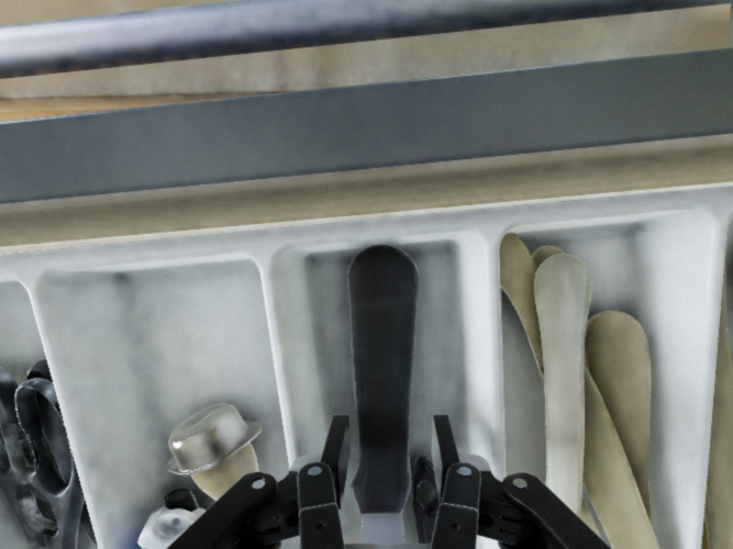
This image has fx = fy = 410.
| gripper lateral delta to the black scissors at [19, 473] | left: 19.8 centimetres |
| the palette knife at [384, 306] lateral position vs fingertips | left: 0.3 centimetres |
| the black scissors forward distance from tips along the gripper's axis | 1.5 centimetres |
